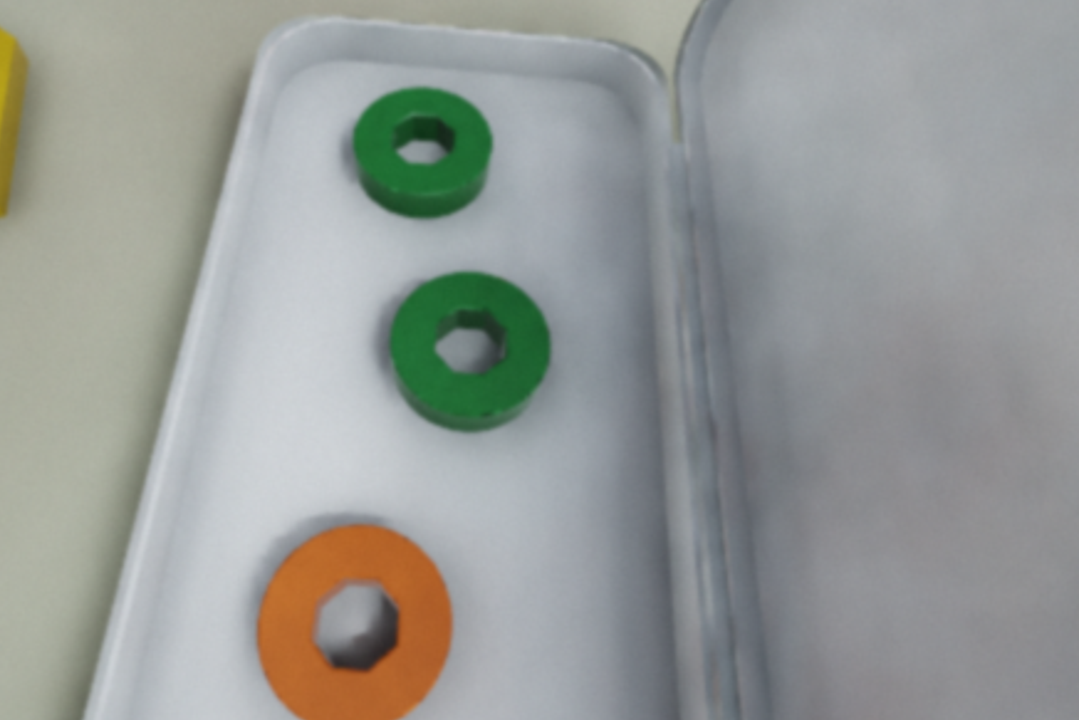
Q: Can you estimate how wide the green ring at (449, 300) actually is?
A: Side to side, the width of the green ring at (449, 300) is about 2.9 centimetres.
